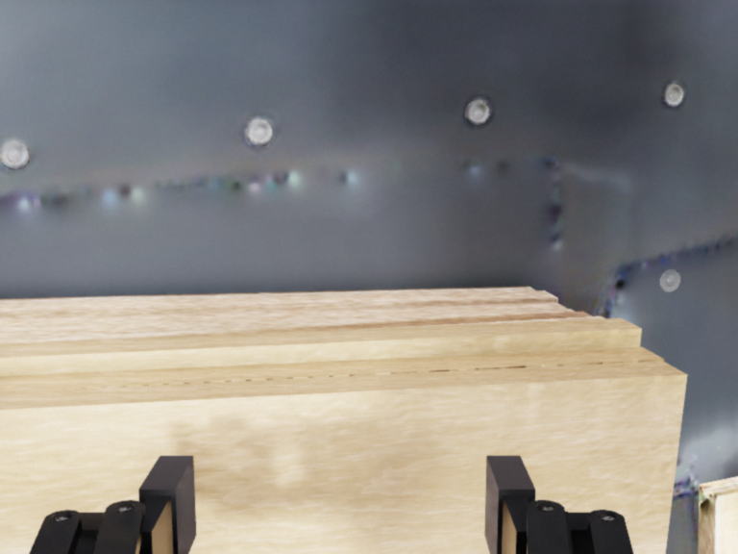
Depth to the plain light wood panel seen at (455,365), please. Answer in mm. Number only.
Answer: 242
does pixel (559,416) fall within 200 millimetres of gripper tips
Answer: yes
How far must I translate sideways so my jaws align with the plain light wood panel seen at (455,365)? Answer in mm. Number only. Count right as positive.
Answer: 30
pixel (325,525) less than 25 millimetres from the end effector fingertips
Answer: no
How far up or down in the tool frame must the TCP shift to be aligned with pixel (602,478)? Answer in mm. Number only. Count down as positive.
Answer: 22
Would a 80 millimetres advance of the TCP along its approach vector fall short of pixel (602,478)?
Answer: no
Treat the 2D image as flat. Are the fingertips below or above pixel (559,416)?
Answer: below
